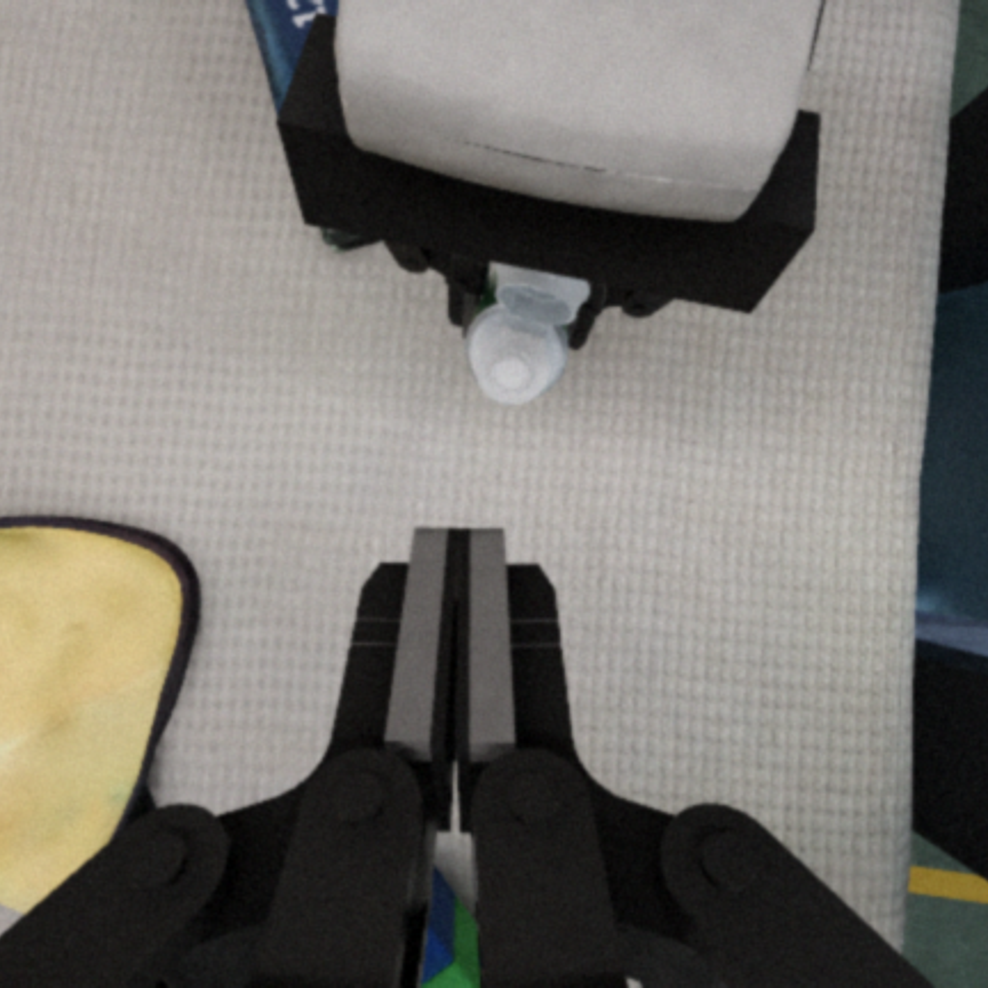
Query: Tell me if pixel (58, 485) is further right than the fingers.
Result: No
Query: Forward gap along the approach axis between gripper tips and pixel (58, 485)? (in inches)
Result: 9.5 in from the fingertips.
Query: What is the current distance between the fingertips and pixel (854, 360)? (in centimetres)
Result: Around 39.6 cm to pixel (854, 360).
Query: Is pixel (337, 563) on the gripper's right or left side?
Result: Going by the photo, left.
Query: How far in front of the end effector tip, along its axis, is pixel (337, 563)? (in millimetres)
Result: Pixel (337, 563): 215 mm.
